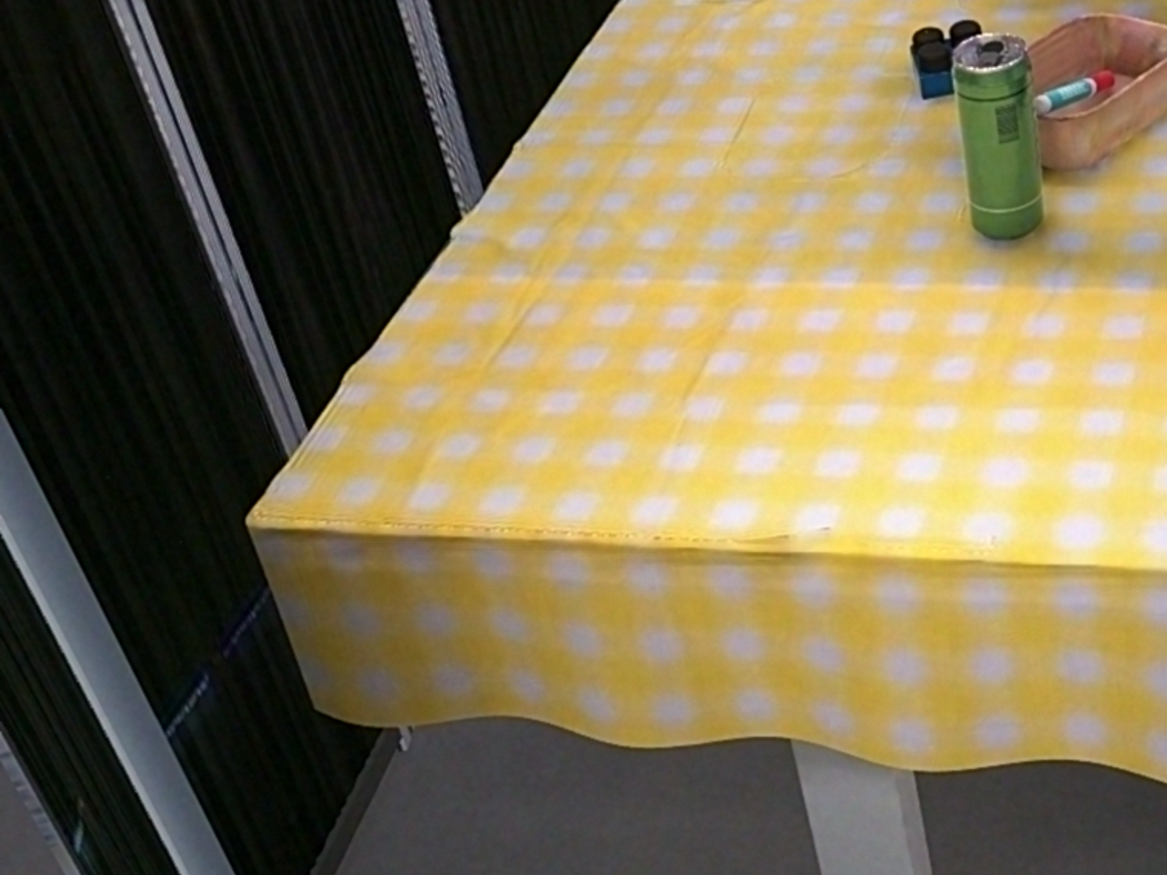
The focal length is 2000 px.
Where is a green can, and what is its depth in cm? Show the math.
Location: (981, 97)
Edge pixels: (988, 34), (1009, 239)
Span in the image = √((1009 − 988)² + (239 − 34)²) = 206 px
Real span ≈ 15.2 cm
Distance from the camera = focal length × real span ÷ span in the image = 2000 × 15.2 ÷ 206 = 147.6 cm
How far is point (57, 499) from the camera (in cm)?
165.5
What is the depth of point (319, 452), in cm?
142.9
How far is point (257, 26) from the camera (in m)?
1.961
